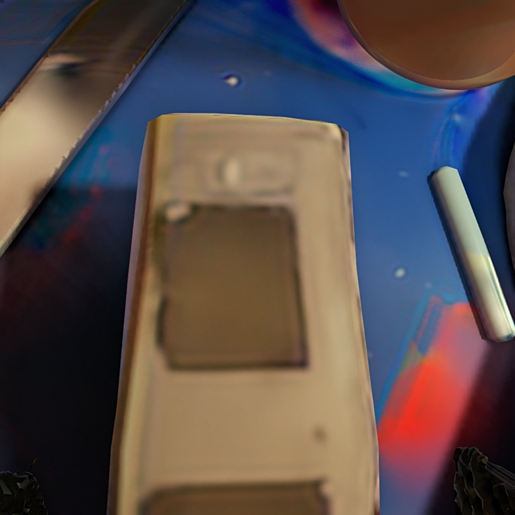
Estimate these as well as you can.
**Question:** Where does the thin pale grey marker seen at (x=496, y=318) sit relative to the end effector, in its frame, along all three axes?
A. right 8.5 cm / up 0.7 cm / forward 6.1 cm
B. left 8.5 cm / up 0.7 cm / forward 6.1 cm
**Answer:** A

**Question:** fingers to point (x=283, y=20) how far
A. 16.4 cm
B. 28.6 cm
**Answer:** A

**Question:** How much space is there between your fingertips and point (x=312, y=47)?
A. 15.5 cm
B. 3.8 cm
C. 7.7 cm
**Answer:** A

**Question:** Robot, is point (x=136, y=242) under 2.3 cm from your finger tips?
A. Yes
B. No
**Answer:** B

